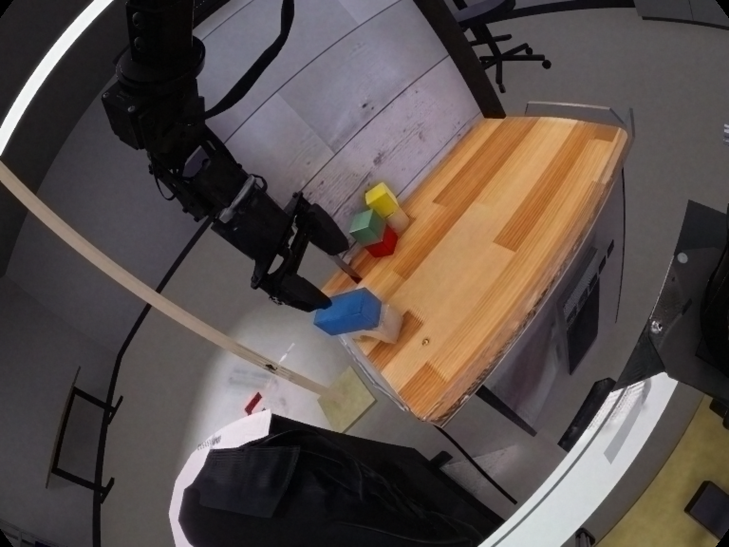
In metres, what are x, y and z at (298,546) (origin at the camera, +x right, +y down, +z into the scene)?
(-0.070, 0.290, 0.230)

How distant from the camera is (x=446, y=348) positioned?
0.260 m

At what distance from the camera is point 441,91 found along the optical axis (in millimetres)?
381

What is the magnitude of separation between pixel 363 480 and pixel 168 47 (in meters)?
0.433

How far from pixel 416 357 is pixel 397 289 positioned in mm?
90

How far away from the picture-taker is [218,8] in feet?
0.705

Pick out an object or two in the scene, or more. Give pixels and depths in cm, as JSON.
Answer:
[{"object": "red block", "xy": [382, 249], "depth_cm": 37.3}, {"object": "yellow block", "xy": [388, 203], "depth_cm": 36.5}, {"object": "blue block", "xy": [347, 317], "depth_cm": 27.7}, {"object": "natural wood arch block", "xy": [395, 319], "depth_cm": 29.9}, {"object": "green block", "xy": [363, 225], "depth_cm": 34.6}]

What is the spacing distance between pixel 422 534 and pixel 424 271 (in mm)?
301

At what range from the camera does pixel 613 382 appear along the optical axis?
0.560ft

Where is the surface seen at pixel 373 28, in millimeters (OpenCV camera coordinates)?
(11, -310, 303)

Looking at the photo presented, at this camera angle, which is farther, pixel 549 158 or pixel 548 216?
pixel 549 158

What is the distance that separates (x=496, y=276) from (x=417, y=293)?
0.284 feet

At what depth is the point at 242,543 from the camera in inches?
10.39

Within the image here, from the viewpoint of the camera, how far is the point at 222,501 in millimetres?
312

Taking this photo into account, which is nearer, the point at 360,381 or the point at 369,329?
the point at 369,329

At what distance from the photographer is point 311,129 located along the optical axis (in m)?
0.329

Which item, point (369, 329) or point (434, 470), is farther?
point (434, 470)

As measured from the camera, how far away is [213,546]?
28.4 cm
